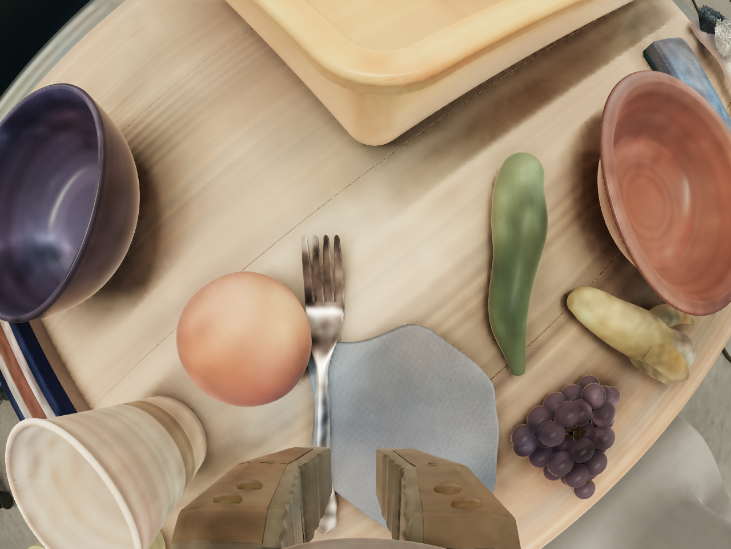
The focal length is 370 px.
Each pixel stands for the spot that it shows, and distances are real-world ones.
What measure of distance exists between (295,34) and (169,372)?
0.215m

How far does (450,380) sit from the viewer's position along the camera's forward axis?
0.209 metres

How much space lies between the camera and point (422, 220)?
22.4 cm

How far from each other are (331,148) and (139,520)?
0.227 meters

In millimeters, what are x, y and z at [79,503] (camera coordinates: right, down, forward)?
(-162, 129, 138)

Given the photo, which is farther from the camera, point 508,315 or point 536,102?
point 536,102

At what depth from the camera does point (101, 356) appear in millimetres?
219

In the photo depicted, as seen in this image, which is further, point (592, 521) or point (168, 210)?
point (592, 521)

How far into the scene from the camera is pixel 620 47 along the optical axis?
23.4cm

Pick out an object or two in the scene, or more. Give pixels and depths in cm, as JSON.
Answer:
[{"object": "steel fork", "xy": [325, 335], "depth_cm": 21.4}, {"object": "orange ball", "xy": [229, 339], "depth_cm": 15.2}, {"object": "yellow half peeled banana", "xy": [620, 323], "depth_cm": 19.2}, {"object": "white round container", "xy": [112, 473], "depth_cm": 11.1}]

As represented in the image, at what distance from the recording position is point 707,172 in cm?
19.4

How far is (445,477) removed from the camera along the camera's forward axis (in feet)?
0.289

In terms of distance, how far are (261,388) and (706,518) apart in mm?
599

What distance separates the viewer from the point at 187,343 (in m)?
0.156

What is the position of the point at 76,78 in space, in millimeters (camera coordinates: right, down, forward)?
(-261, -176, 232)

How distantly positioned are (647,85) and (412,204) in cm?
18.2

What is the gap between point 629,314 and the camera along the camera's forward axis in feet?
0.631

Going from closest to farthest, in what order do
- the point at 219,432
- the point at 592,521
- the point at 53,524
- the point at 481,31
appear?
the point at 481,31 → the point at 53,524 → the point at 219,432 → the point at 592,521
